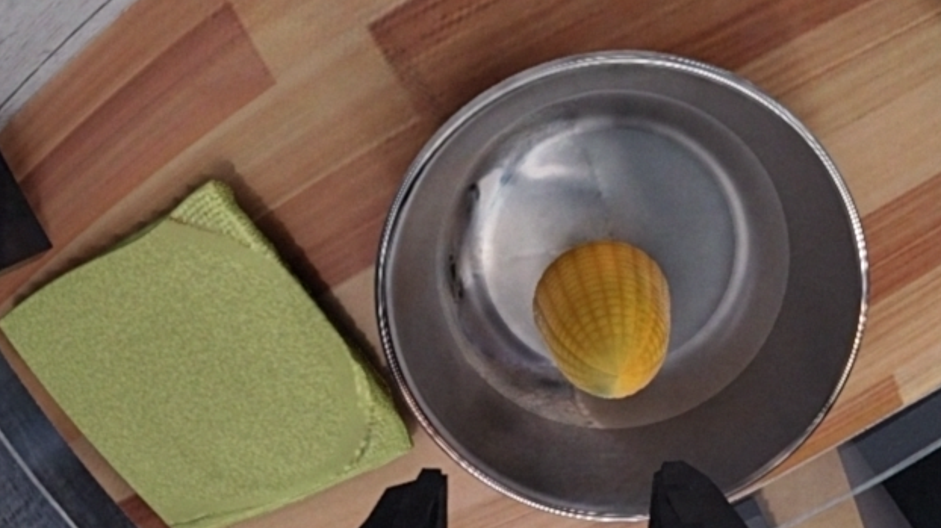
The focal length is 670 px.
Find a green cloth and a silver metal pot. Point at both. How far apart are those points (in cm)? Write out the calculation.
Green cloth: at (152, 353), depth ≈ 19.3 cm
Silver metal pot: at (755, 309), depth ≈ 19.1 cm
Gap in the image plane ≈ 19.0 cm
Depth gap = 19.3 - 19.1 = 0.2 cm
Distance = √(gap in the image plane² + depth gap²) = √(19.0² + 0.2²) = 19.0 cm
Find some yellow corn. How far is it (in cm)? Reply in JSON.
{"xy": [598, 324], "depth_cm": 16.2}
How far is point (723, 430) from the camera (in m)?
0.18
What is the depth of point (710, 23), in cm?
17.3
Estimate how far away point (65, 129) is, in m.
0.18
